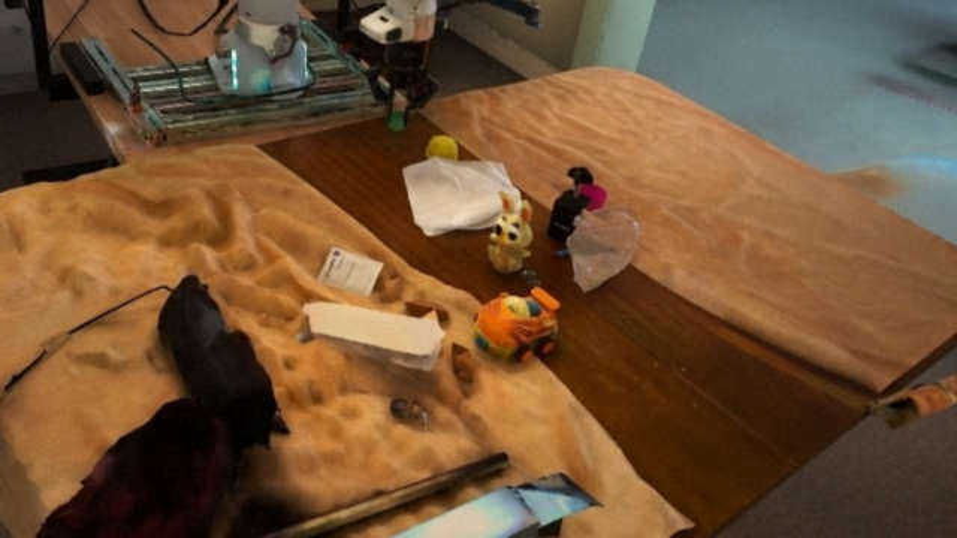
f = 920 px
(1) For a two-finger grasp, how wide is the translucent plastic bag at (x=613, y=242)? Use mm.
Solution: The estimated width of the translucent plastic bag at (x=613, y=242) is 108 mm.
(2) What depth does the camera see the translucent plastic bag at (x=613, y=242) at? Use mm.
Solution: The photo places the translucent plastic bag at (x=613, y=242) at a depth of 1476 mm.
(3) how far away is the black fabric bag at (x=229, y=359) from the camera in this shot
Use mm.
Solution: From the lens, the black fabric bag at (x=229, y=359) is about 1076 mm away.
(4) Guess how far the orange toy car at (x=521, y=326) is from the lens. Use mm.
Solution: The range from the camera to the orange toy car at (x=521, y=326) is 1237 mm.
